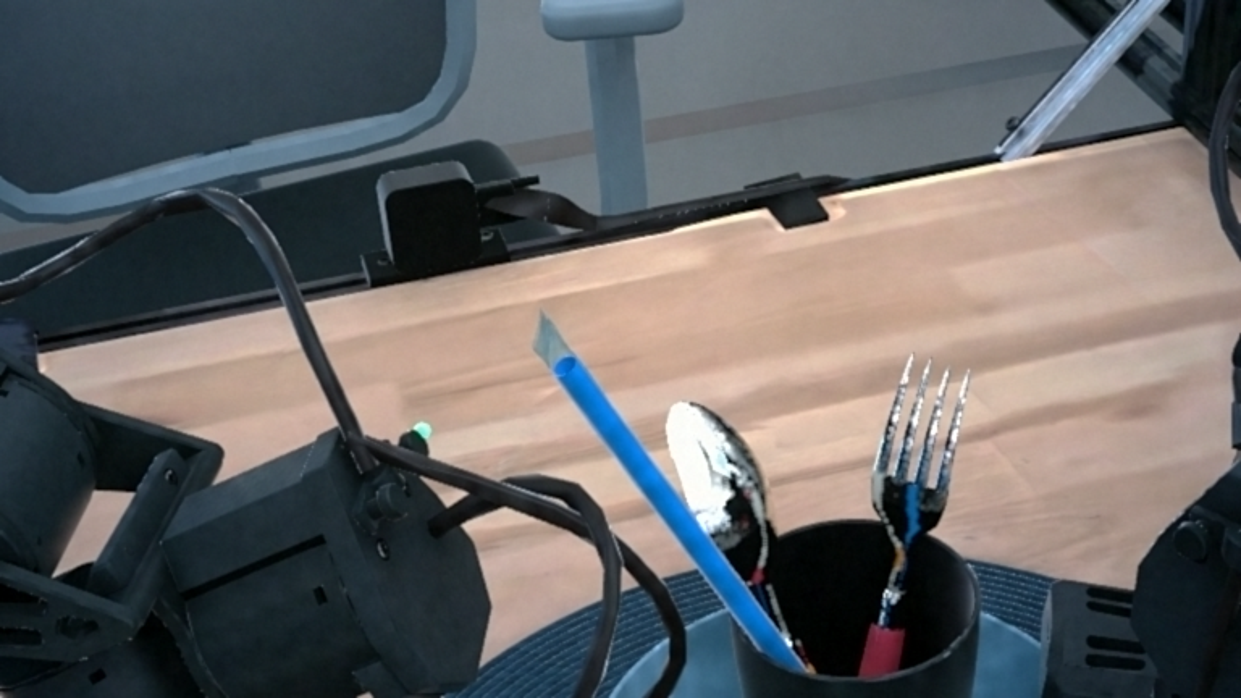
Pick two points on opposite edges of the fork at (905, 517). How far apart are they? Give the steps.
Physical size ≈ 2.1 cm
Opposite edges: (876, 512), (938, 524)
Apparent size = √((938 - 876)² + (524 - 512)²) = 63 px
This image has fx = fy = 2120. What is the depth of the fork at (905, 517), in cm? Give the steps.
Depth = focal length × physical size / apparent size = 2120 × 2.1 / 63 = 70.7 cm
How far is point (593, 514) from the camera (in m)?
0.548
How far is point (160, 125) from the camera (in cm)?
185.2
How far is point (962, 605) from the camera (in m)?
0.661
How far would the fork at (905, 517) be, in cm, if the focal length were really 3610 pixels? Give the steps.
Depth = focal length × physical size / apparent size = 3610 × 2.1 / 63 = 120.3 cm
